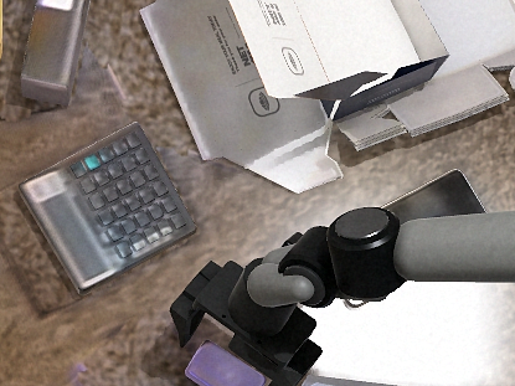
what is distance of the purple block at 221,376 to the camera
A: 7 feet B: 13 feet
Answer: A
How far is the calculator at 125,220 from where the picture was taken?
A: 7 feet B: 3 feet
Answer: A
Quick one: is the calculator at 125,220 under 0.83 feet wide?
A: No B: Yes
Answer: B
